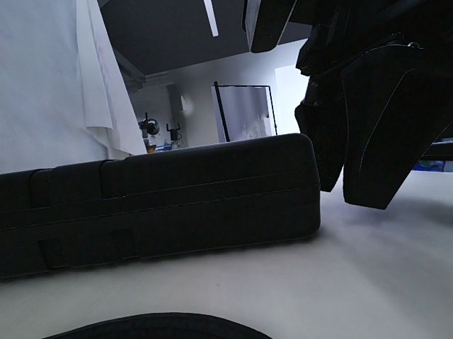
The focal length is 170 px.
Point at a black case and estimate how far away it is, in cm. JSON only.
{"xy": [231, 211], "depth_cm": 8.5}
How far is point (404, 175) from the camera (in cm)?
8.9
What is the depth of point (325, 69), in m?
0.116
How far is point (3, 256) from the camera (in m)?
0.088
